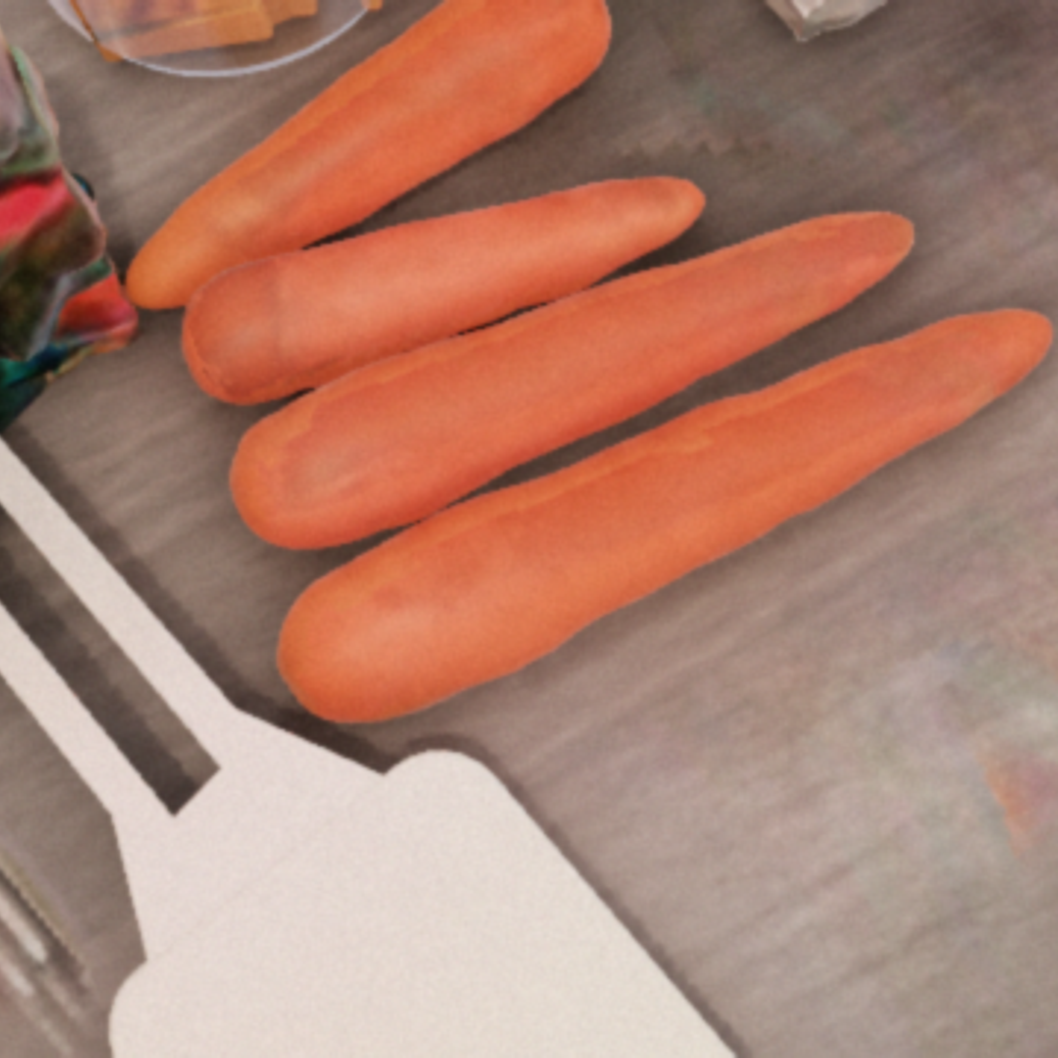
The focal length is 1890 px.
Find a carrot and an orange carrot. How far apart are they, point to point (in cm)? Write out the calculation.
Carrot: at (504, 401), depth ~ 47.3 cm
Orange carrot: at (445, 95), depth ~ 50.1 cm
Difference across the image ~ 8.4 cm
Depth difference = 50.1 - 47.3 = 2.8 cm
Distance = sqrt(difference across the image**2 + depth difference**2) = sqrt(8.4**2 + 2.8**2) = 8.9 cm
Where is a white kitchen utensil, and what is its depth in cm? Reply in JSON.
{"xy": [415, 906], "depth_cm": 41.8}
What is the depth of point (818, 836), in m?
0.47
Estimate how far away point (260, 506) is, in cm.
47.3
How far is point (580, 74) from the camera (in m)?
0.51
